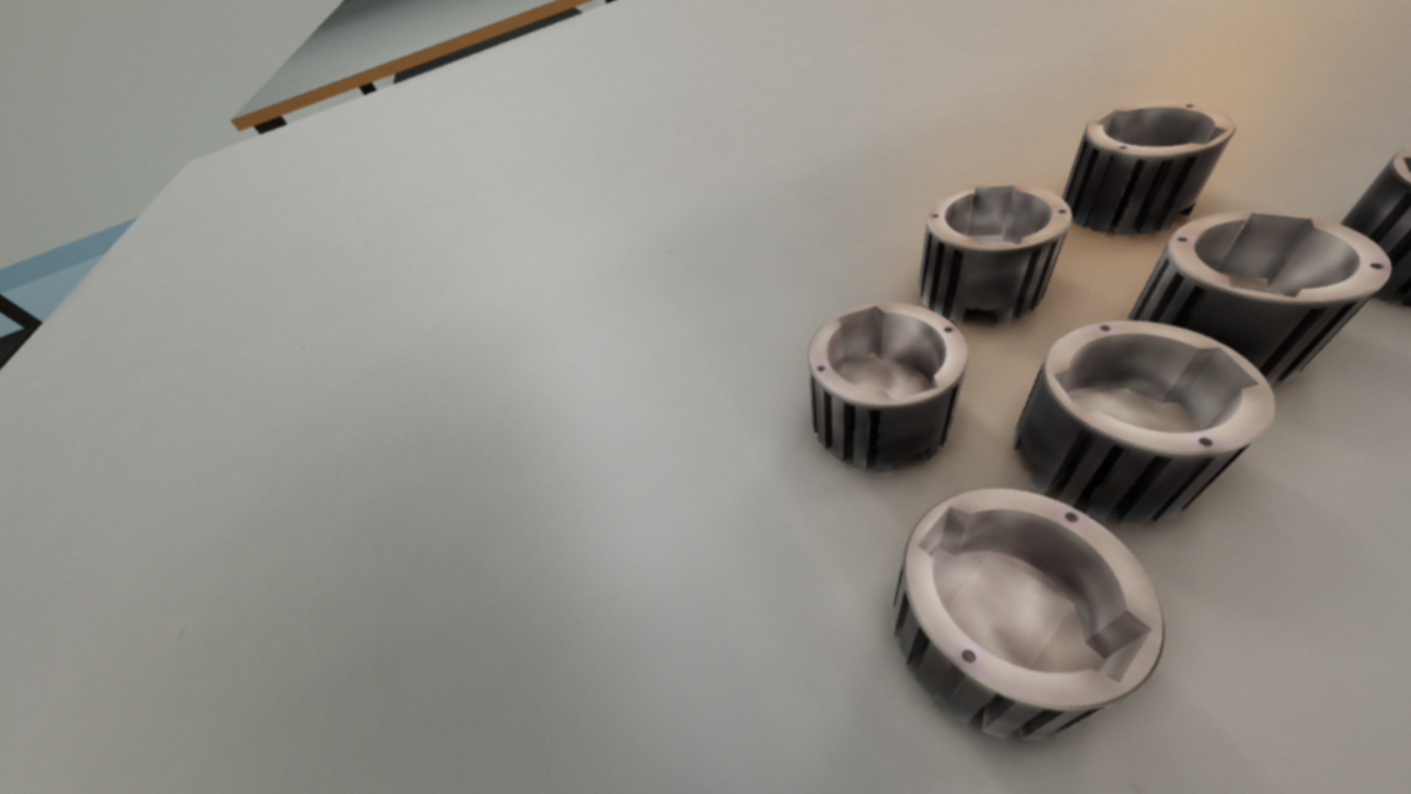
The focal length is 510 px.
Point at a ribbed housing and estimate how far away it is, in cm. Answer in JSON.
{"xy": [1110, 437], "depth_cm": 13.4}
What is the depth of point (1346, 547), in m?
0.14
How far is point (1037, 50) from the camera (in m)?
0.38
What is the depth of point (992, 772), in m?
0.12
